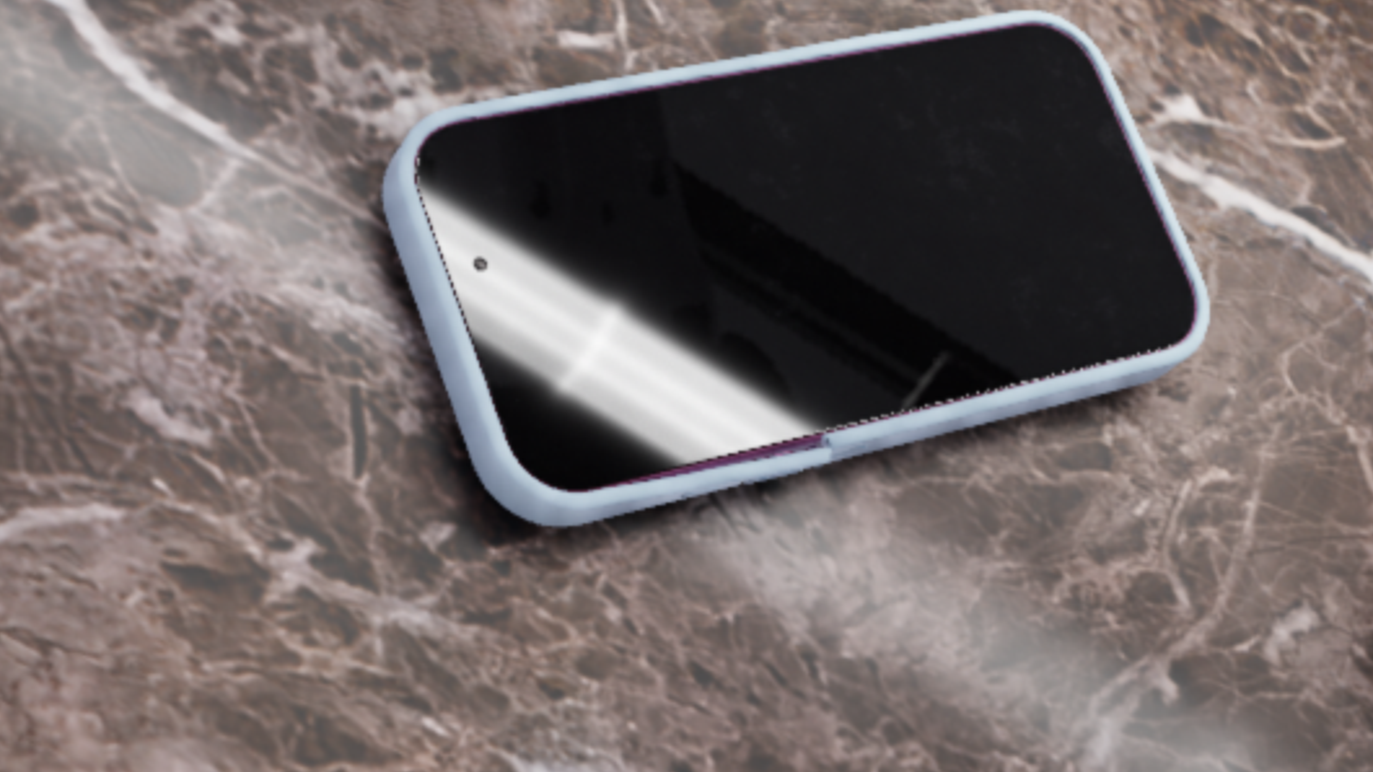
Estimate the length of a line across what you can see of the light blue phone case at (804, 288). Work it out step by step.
Actual span ≈ 7.8 cm
Opposite edges: (749, 57), (845, 458)
Span in the image = sqrt((845 - 749)^2 + (458 - 57)^2) = 412 px
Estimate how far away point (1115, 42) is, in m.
0.57
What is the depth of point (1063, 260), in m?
0.52
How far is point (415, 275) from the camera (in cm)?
47.9
